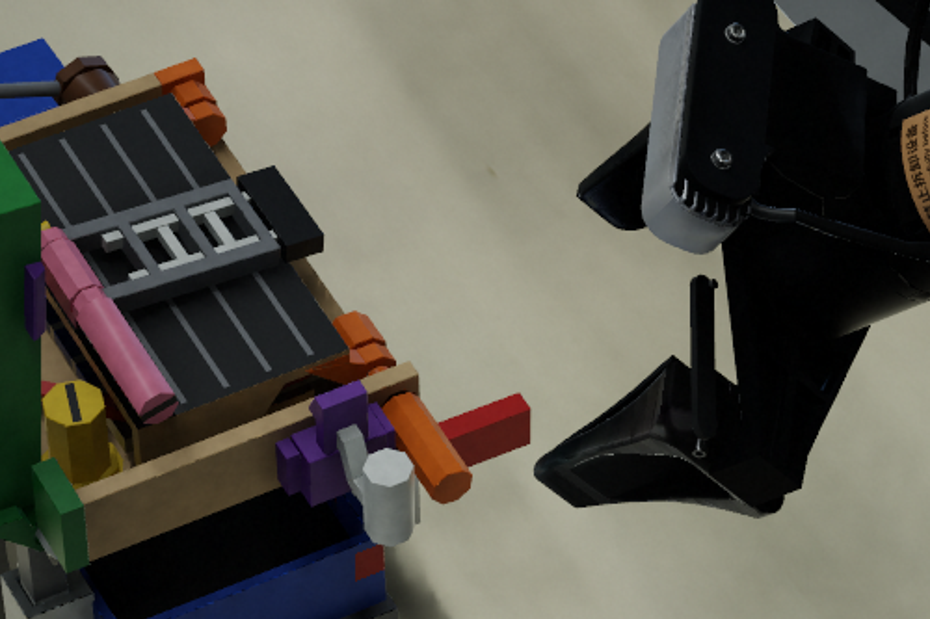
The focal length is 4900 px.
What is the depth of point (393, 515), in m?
1.54
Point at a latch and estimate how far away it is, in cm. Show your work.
Location: (380, 480)
Edges: (314, 398), (394, 546)
Size in pixels = sqrt((394 - 314)^2 + (546 - 398)^2) = 168 px
Physical size ≈ 5.3 cm
Depth = focal length * physical size / size in pixels = 4900 * 5.3 / 168 = 154.6 cm
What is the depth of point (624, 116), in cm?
186.3
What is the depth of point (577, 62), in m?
1.88
